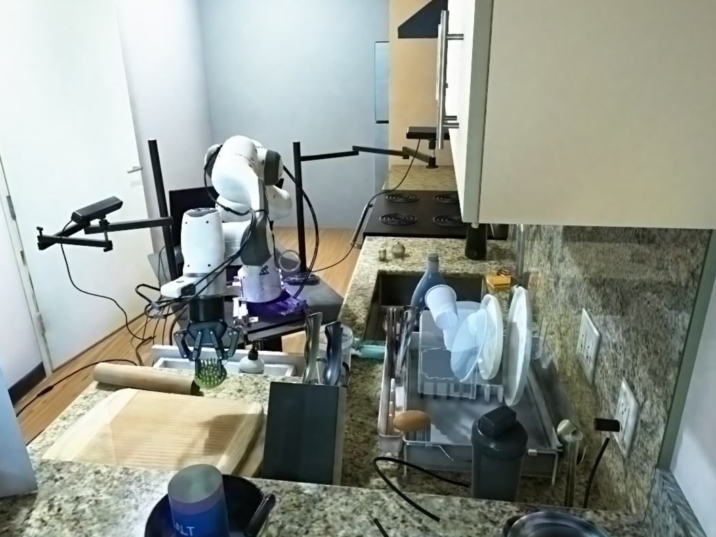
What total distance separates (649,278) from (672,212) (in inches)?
8.38

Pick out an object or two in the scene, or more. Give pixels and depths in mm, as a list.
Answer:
- blue can (200, 533): 751 mm
- large white plate (517, 349): 1211 mm
- knife (332, 355): 1012 mm
- wall cupboard door (473, 115): 644 mm
- green scrub brush (209, 371): 1185 mm

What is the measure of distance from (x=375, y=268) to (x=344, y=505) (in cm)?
125.4

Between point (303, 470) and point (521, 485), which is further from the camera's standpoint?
point (521, 485)

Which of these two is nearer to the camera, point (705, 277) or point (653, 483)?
point (705, 277)

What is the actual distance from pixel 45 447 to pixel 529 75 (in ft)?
3.92

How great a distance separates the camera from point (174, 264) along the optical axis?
6.638 ft

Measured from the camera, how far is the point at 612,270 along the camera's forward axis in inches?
39.69

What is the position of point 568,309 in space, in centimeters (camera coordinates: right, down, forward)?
(50.2, 9.6, 131.6)

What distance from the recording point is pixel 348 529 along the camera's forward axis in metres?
0.84

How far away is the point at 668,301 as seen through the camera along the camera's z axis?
775mm

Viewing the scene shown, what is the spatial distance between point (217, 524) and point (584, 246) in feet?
2.95

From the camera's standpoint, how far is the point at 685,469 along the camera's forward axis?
755mm

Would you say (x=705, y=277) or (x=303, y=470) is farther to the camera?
(x=303, y=470)

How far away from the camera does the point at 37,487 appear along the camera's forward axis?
2.998 ft

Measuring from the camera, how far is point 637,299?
0.89 m

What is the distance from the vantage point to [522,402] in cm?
127.4

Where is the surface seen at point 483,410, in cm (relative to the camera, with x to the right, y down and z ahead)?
(28.2, 32.0, 124.9)
